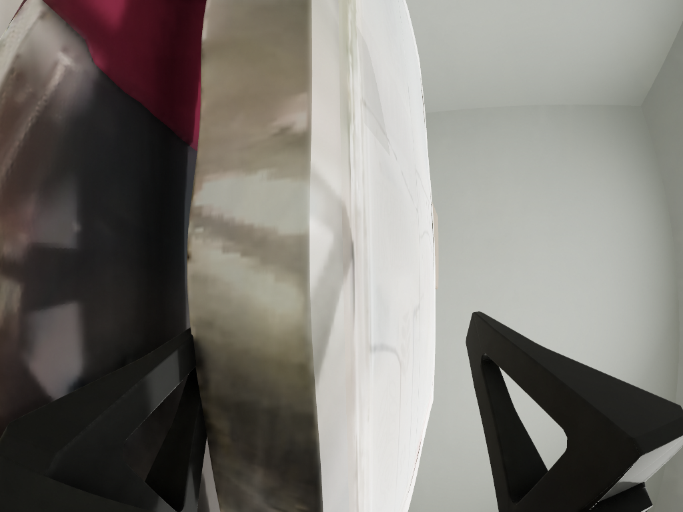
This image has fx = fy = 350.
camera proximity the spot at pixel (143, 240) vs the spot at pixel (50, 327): the spot at pixel (50, 327)
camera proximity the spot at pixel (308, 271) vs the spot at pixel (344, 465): the spot at pixel (308, 271)
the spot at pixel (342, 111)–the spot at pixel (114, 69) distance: 8.2 cm
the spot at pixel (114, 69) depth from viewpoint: 9.2 cm
